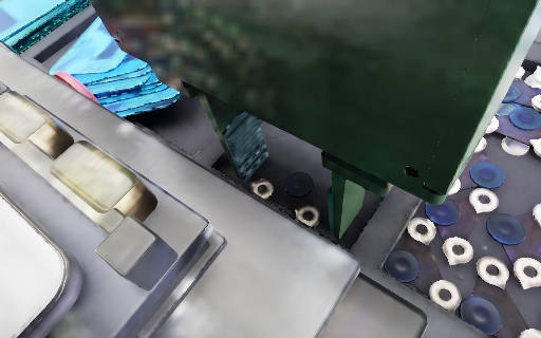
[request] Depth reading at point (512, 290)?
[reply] Maybe 168 millimeters.
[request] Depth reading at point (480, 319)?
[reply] Maybe 162 millimeters.
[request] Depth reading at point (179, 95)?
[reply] Maybe 251 millimeters.
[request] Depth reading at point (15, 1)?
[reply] Maybe 369 millimeters.
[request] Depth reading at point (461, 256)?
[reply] Maybe 178 millimeters.
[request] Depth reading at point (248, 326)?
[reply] Maybe 100 millimeters.
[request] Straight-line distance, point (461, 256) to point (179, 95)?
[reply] My estimate is 199 millimeters.
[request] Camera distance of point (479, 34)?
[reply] Close to 58 millimeters.
